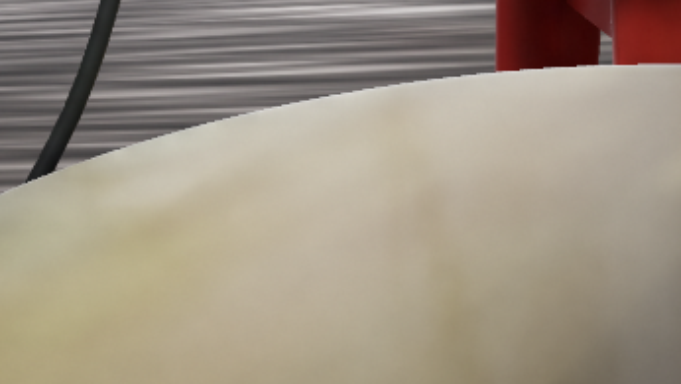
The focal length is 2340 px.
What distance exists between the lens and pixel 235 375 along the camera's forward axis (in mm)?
510

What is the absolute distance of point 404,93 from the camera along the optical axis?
2.261 feet

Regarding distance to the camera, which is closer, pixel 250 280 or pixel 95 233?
pixel 250 280

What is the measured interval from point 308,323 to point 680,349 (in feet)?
0.295

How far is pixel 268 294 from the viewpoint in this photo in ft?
1.813

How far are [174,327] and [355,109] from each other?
0.156 m

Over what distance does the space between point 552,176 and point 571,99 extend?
0.064 m

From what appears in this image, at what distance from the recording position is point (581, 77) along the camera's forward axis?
678 millimetres

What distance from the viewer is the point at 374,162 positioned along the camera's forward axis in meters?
0.633

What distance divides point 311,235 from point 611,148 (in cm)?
8.6

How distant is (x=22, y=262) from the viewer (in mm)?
599

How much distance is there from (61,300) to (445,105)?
0.494ft

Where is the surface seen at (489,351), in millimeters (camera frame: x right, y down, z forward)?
(32, 34, 502)

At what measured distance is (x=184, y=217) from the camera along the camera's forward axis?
2.013 ft

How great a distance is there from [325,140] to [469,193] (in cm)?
7.2

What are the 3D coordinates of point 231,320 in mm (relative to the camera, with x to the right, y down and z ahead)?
(-25, 29, 541)

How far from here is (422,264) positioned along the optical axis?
1.824ft

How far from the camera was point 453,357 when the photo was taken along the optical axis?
0.501 m

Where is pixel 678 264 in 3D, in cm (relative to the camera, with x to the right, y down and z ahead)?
(7.7, 1.7, 53.2)
